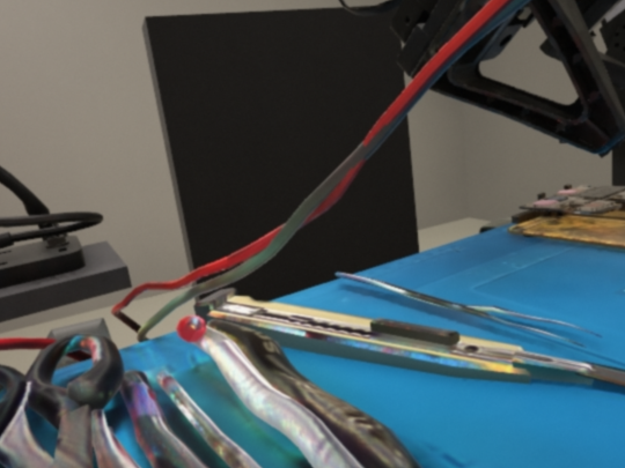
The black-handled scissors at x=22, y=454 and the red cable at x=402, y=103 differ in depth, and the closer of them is the red cable.
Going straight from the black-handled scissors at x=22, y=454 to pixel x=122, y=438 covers 0.025 meters.
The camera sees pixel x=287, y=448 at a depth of 0.117 meters.
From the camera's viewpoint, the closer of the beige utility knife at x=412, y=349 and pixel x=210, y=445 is pixel x=210, y=445.
